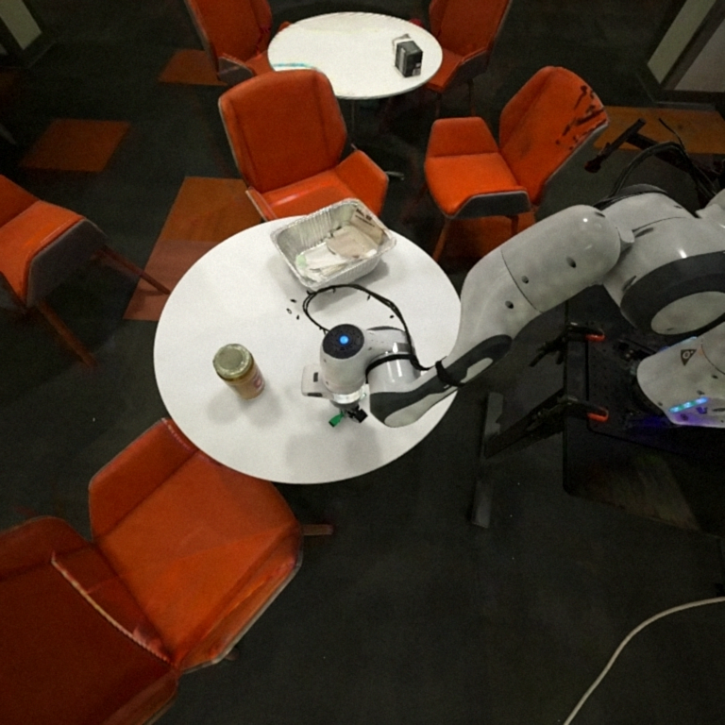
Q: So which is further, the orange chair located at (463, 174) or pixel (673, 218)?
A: the orange chair located at (463, 174)
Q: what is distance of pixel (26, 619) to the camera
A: 74.8 centimetres
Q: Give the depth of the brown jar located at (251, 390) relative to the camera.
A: 85.2 centimetres
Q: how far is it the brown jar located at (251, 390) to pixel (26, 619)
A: 68.1 centimetres
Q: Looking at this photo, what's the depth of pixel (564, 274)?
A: 40.6 centimetres
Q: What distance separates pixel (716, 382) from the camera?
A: 63.4 centimetres
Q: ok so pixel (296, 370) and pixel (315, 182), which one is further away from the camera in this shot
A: pixel (315, 182)
